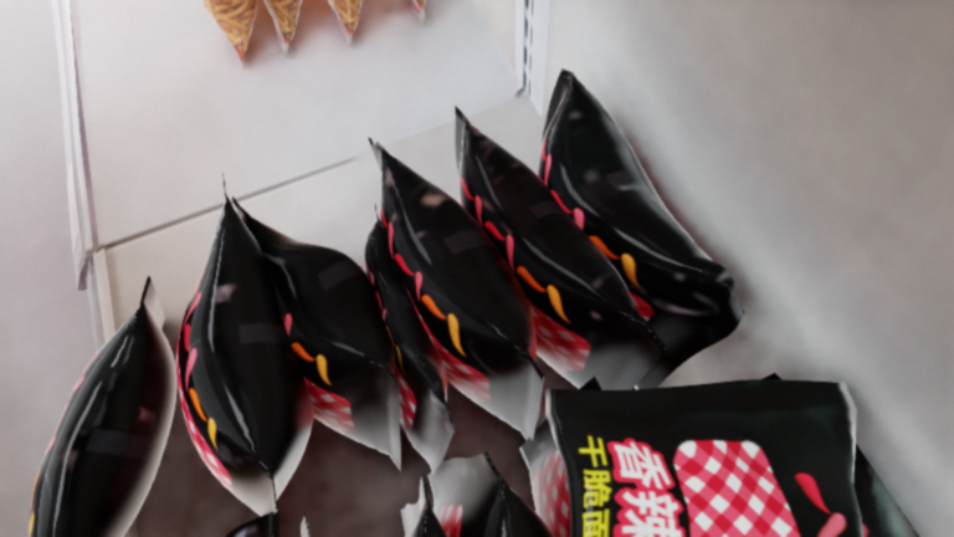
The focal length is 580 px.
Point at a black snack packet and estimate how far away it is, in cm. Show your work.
Location: (109, 472)
Edges: (69, 397), (167, 439)
Apparent span = √((167 - 69)² + (439 - 397)²) = 107 px
Physical span ≈ 5.0 cm
Distance = focal length · physical span / apparent span = 580 · 5.0 / 107 = 27.1 cm
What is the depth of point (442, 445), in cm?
26.6
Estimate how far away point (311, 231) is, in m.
0.413
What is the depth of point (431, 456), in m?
0.299
